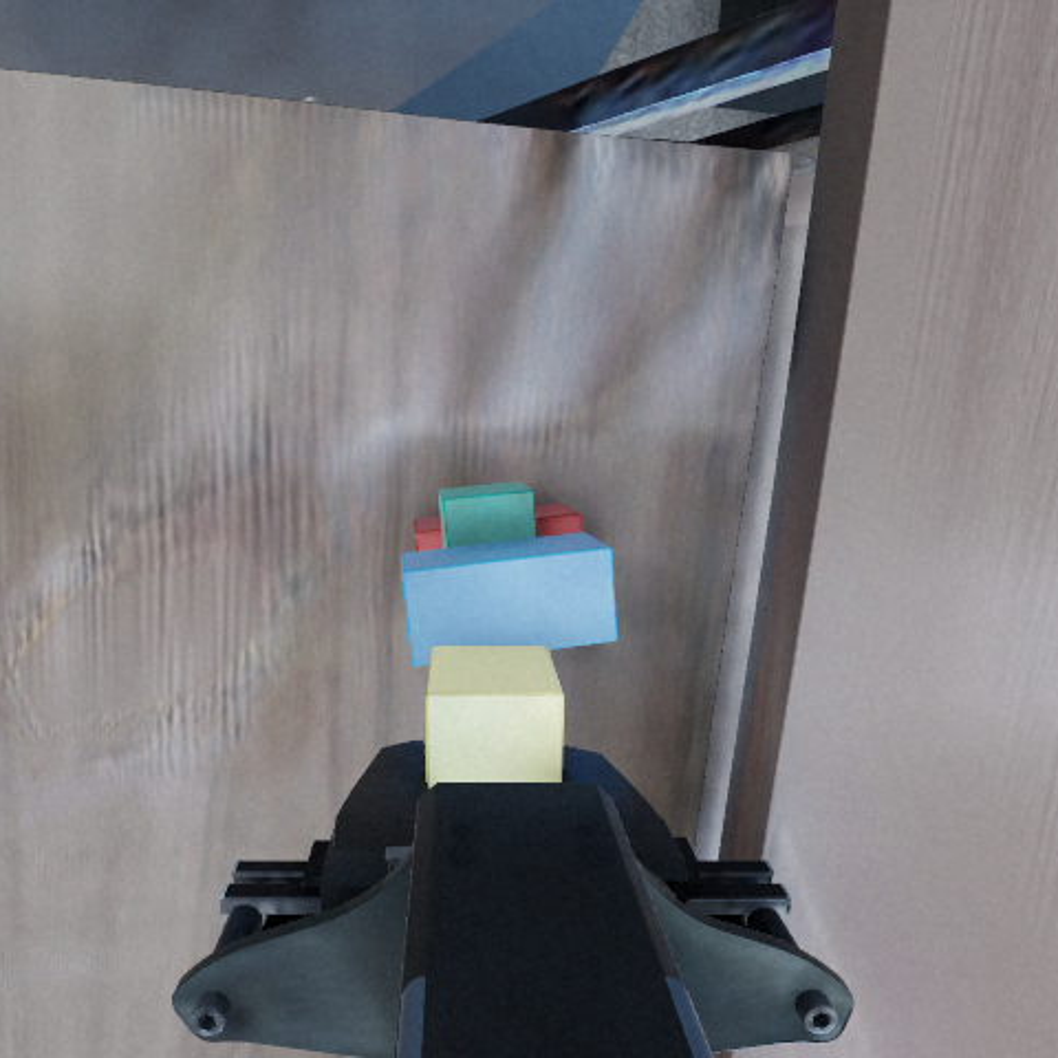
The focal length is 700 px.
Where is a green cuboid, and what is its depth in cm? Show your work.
Position in the image: (490, 521)
Opposite edges: (441, 518), (535, 509)
Span in the image = sqrt((535 - 441)^2 + (518 - 509)^2) = 94 px
Physical span: about 3.0 cm
Depth = focal length * physical span / span in the image = 700 * 3.0 / 94 = 22.3 cm
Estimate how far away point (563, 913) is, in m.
0.077
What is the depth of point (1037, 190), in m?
0.151
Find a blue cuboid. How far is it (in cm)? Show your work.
Position in the image: (459, 605)
Opposite edges: (405, 609), (614, 585)
Span in the image = sqrt((614 - 405)^2 + (609 - 585)^2) = 210 px
Physical span: about 6.0 cm
Depth = focal length * physical span / span in the image = 700 * 6.0 / 210 = 20.0 cm
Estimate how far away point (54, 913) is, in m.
0.295
